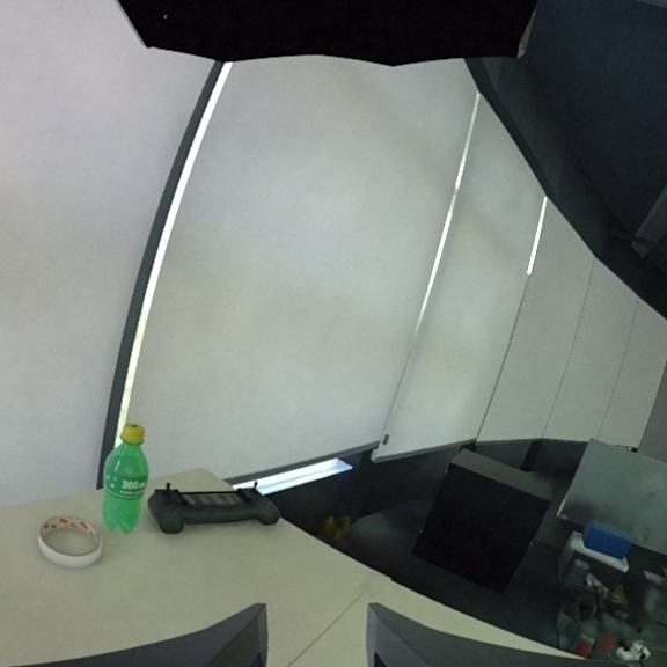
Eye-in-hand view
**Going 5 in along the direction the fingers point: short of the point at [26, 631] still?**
Yes

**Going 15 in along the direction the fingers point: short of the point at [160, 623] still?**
No

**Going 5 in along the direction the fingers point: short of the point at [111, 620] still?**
Yes

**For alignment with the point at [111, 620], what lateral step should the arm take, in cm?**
Left by 21.9 cm

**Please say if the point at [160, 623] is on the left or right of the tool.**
Left

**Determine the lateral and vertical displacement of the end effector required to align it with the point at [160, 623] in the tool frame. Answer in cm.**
Left by 17.2 cm, then down by 22.3 cm

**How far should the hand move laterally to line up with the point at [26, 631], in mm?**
Left by 286 mm

